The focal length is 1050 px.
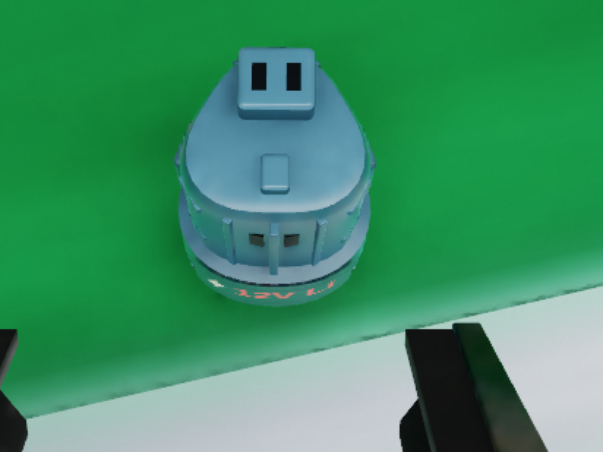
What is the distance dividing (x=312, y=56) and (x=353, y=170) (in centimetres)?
2.3

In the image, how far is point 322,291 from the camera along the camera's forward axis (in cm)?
25.2

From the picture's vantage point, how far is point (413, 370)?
0.158 metres

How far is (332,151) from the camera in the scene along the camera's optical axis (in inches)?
7.89

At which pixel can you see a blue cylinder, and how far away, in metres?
(242,157), 0.200 metres

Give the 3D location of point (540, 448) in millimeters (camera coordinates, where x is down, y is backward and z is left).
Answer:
(29, -137, -31)

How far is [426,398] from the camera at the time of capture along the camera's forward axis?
0.148 m

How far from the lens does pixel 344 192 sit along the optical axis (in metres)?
0.199

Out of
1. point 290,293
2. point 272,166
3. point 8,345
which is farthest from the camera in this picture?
point 290,293

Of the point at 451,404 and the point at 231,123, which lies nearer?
the point at 451,404

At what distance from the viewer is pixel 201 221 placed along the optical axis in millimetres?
215

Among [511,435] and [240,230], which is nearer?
[511,435]

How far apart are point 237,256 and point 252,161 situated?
0.036m

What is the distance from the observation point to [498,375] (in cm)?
15.3

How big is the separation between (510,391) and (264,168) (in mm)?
68

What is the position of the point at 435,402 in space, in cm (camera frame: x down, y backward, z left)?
(2.5, -14.7, -1.9)

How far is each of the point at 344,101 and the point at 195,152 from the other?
3.1 cm

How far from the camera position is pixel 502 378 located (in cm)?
15.2
